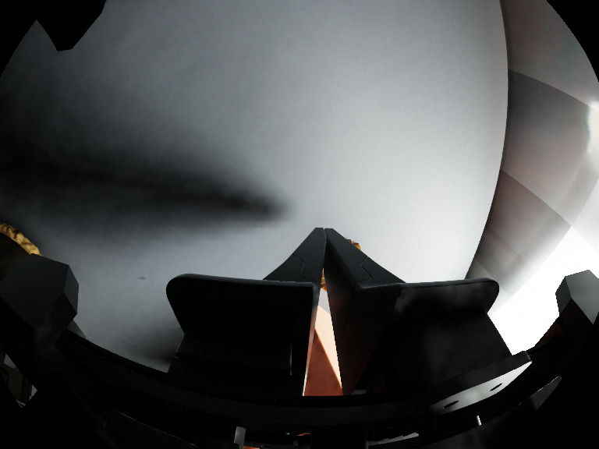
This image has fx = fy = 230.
Which way and how far, on each of its three axes, should the hand travel to reach the point at (x=435, y=201)?
=> 9.4 centimetres to the right, 0.1 centimetres up and 5.7 centimetres forward, gripper frame.
In which lateral direction, left or right, does the point at (x=458, y=197) sit relative to the gripper?
=> Should be right.
Looking down the gripper's axis, how far ahead of the tips is the point at (x=458, y=197)?
=> Still 7.0 centimetres.
how much do we translate the arm in the plane normal to the approach direction to target the point at (x=335, y=118)
=> 0.4 centimetres to the right and 5.6 centimetres up.
What is the distance between the camera and the point at (x=335, y=118)?
=> The point at (x=335, y=118) sits about 9.2 centimetres away.
